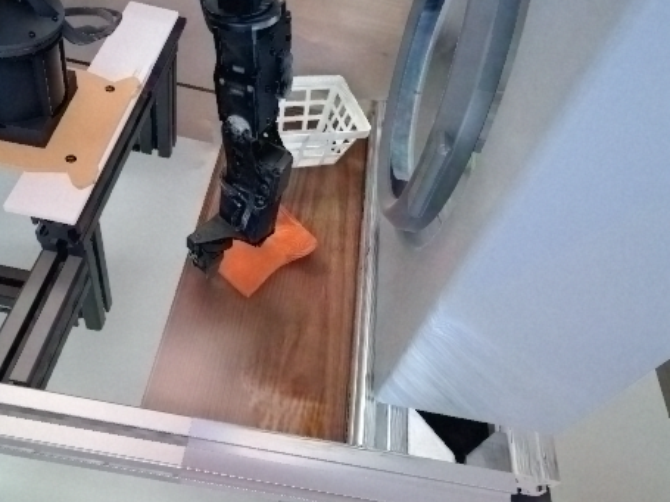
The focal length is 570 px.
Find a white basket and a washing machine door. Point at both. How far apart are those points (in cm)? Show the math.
White basket: pixel (315, 152), depth ~ 67.6 cm
Washing machine door: pixel (443, 142), depth ~ 32.7 cm
Gap across the image ~ 9.6 cm
Depth gap = 67.6 - 32.7 = 34.9 cm
Straight-line distance = sqrt(gap across the image**2 + depth gap**2) = sqrt(9.6**2 + 34.9**2) = 36.2 cm
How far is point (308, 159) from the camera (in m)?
0.666
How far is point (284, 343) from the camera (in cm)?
51.6
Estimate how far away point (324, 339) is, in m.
0.526
